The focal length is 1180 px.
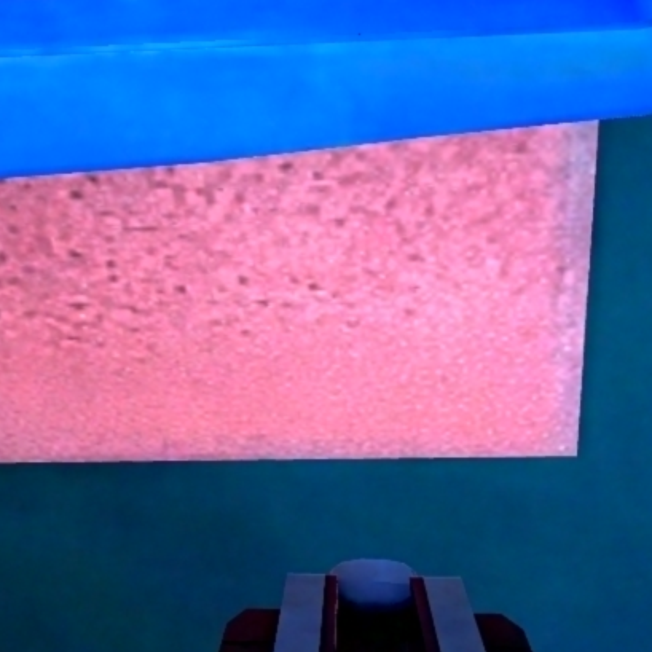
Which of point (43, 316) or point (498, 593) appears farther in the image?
point (498, 593)

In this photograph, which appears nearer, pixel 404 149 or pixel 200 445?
pixel 404 149

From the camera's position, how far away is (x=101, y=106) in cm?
13.2

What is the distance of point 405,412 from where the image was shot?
0.775 feet

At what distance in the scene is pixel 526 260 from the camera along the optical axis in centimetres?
21.7

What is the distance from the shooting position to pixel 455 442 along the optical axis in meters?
0.24

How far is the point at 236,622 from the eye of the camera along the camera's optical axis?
5.72 inches

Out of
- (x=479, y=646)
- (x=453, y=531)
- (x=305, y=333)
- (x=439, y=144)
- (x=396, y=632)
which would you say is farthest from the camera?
(x=453, y=531)

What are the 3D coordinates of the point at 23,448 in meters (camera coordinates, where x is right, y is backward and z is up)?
(-0.063, -0.246, -0.026)

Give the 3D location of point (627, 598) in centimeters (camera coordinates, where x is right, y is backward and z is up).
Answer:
(6.8, -26.3, -6.2)

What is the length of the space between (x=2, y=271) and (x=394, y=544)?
10.2cm

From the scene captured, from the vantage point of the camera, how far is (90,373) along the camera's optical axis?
0.23 meters

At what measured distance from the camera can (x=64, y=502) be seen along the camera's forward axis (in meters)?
0.26

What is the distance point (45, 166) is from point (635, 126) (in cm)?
11.1

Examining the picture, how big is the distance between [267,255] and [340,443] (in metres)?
0.04

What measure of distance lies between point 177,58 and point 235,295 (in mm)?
98

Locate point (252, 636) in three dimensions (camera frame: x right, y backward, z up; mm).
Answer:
(-9, -141, -38)

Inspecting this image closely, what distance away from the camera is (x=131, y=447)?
244mm

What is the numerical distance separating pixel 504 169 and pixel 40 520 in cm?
12.8

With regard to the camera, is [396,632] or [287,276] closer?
[396,632]

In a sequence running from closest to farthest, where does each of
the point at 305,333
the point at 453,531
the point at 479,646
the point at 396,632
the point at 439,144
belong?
1. the point at 479,646
2. the point at 396,632
3. the point at 439,144
4. the point at 305,333
5. the point at 453,531

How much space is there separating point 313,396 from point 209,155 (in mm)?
107

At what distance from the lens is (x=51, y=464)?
25.0cm
